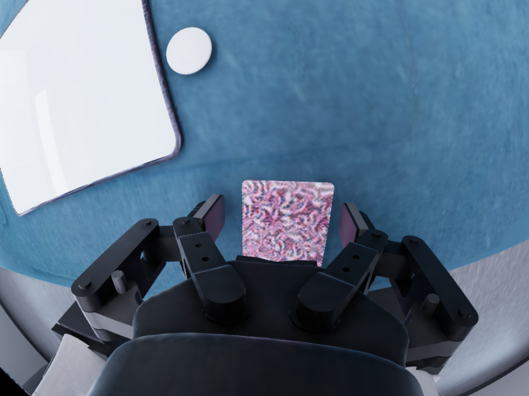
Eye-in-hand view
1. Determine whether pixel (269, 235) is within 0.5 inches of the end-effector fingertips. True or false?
false
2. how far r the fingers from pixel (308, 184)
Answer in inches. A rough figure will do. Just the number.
1
